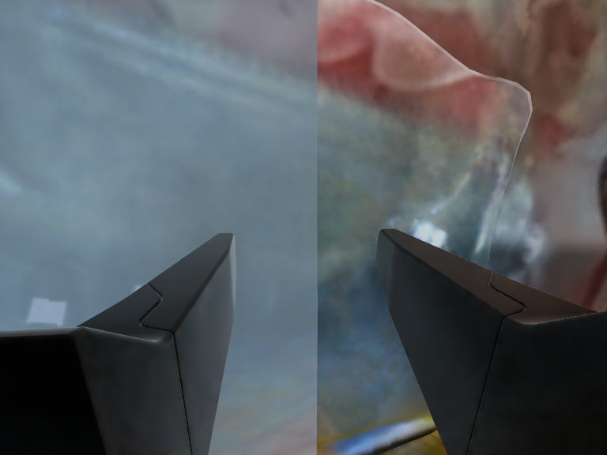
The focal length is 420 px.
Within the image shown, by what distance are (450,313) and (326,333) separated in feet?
0.205

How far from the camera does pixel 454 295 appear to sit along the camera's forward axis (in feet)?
0.241

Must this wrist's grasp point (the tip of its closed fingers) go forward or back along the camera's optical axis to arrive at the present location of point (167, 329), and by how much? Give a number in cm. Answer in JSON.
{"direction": "back", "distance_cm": 5.3}

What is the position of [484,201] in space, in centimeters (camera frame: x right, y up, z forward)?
(5.6, 0.8, 13.1)

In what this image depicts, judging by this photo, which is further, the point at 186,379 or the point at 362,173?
the point at 362,173

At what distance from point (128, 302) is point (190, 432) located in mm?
23

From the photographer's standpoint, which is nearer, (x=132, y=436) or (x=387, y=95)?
(x=132, y=436)

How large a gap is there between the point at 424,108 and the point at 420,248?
51mm

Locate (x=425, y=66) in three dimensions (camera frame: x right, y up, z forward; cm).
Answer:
(3.5, 4.6, 12.1)

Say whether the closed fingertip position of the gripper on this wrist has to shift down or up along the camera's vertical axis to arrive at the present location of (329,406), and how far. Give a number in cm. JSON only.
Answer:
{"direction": "down", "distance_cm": 5.2}

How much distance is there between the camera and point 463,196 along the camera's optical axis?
0.425ft

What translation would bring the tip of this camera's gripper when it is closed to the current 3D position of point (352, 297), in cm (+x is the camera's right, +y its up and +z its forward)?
(1.4, -1.6, 2.0)

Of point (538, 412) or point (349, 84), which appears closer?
point (538, 412)

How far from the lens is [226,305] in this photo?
9.1cm

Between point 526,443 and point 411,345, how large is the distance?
0.113ft

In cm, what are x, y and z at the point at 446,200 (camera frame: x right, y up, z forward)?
(4.4, 0.8, 12.9)

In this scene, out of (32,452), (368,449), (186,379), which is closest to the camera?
(32,452)

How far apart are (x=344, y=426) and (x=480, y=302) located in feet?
0.298

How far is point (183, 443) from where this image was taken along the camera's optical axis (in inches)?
2.51

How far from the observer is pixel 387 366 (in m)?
0.136

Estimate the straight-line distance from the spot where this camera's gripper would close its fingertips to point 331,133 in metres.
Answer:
0.035

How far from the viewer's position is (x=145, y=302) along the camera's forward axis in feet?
0.218

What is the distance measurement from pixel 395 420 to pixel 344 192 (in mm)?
78

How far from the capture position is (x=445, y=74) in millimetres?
122

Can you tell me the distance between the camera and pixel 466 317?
70mm

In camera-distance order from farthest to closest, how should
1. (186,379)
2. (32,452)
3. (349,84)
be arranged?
1. (349,84)
2. (186,379)
3. (32,452)

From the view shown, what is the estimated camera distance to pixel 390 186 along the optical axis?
0.416 feet
